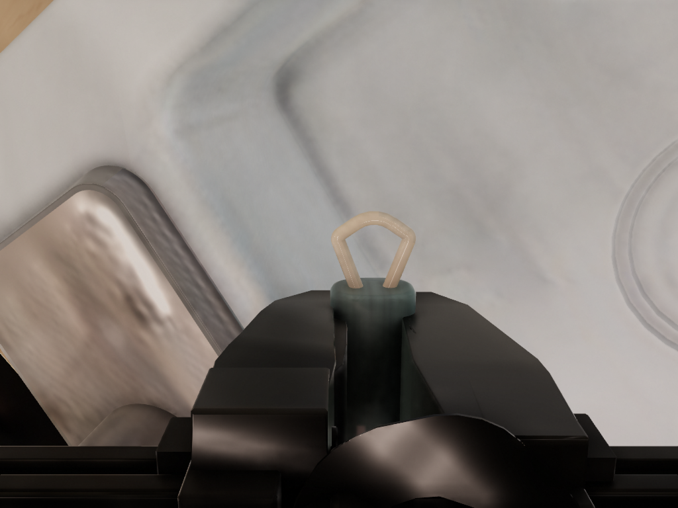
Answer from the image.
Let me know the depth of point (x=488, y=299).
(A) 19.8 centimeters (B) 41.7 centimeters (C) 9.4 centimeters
A
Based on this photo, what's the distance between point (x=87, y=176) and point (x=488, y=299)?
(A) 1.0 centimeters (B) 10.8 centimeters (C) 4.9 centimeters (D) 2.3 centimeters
B
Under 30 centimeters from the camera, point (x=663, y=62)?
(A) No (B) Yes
B
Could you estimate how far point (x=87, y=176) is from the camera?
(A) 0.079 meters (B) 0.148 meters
B
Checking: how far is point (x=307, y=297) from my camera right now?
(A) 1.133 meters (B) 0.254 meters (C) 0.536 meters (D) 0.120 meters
D
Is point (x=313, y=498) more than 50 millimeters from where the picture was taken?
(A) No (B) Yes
B
